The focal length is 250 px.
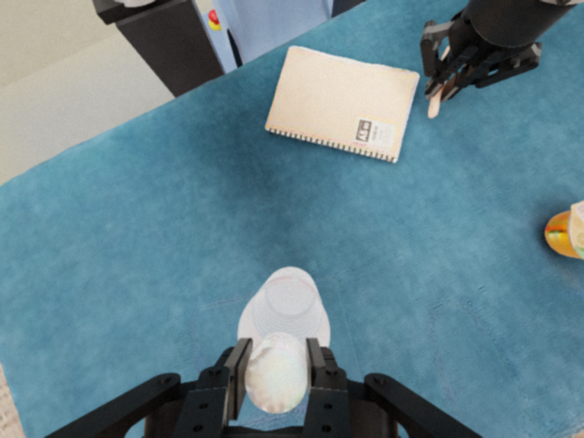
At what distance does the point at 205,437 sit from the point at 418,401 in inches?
2.66

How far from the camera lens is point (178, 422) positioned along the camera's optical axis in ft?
0.215

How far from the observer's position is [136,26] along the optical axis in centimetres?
44.4

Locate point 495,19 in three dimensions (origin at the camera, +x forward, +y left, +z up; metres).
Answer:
(0.216, -0.179, 0.175)

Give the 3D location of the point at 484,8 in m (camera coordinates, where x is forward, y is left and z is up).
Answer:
(0.219, -0.172, 0.187)

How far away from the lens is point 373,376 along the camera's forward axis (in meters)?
0.095

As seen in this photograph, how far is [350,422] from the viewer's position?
9.2 centimetres

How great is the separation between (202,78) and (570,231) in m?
0.738

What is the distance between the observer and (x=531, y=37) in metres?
0.221

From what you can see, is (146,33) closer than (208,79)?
Yes

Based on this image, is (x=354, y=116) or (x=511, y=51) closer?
(x=511, y=51)

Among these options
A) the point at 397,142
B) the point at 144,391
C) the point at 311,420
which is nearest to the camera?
the point at 311,420

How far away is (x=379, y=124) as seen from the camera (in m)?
0.383

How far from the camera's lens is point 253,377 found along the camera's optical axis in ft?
0.395

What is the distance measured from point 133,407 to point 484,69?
41.1 cm

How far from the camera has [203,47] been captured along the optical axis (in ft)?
1.745

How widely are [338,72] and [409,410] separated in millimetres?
436

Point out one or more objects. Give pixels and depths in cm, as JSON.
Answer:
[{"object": "spiral notebook", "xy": [367, 105], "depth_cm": 38.8}]
